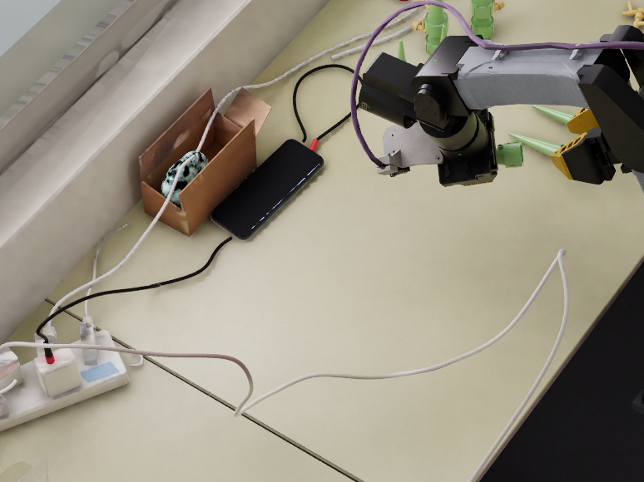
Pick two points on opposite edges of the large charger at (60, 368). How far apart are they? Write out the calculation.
True size ≈ 4.4 cm
Edges: (38, 375), (77, 363)
Size in the image = √((77 − 38)² + (375 − 363)²) = 41 px
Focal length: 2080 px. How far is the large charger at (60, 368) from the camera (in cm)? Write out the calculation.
Depth = focal length × true size / size in the image = 2080 × 4.4 / 41 = 223.2 cm
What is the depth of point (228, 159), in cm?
249.8
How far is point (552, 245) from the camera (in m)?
2.515
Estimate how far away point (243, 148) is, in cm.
251.7
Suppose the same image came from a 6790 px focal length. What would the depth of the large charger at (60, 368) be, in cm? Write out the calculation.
Depth = focal length × true size / size in the image = 6790 × 4.4 / 41 = 728.7 cm
